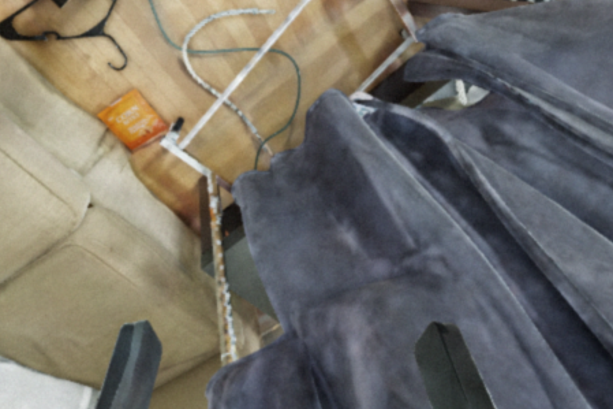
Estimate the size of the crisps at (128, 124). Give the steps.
Actual size ≈ 14.0 cm
Edges: (116, 135), (150, 106)
Size in pixels = √((150 − 116)² + (135 − 106)²) = 45 px
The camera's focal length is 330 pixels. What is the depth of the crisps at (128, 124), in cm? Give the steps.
Distance from the camera = focal length × actual size / size in pixels = 330 × 14.0 / 45 = 102.7 cm
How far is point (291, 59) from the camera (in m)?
1.010
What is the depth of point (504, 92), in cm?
33.7
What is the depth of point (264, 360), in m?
0.278
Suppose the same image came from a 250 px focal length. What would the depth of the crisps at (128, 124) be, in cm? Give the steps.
Distance from the camera = focal length × actual size / size in pixels = 250 × 14.0 / 45 = 77.8 cm
